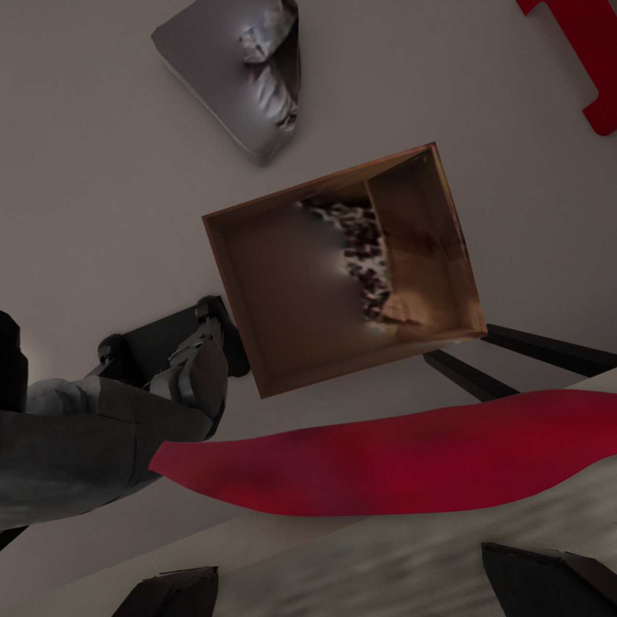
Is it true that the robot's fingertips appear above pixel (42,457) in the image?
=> no
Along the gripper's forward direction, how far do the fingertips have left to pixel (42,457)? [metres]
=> 0.120 m
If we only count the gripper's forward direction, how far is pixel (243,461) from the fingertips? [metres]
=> 0.014 m
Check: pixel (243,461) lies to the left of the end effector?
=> yes
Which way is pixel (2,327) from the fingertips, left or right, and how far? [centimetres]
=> 20.2 cm left
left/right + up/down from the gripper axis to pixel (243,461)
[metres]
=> 0.029 m left / 0.018 m up
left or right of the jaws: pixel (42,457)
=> left
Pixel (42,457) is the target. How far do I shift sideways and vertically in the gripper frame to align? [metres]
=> 0.165 m left / 0.011 m down
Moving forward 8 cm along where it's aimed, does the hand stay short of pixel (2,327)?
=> yes
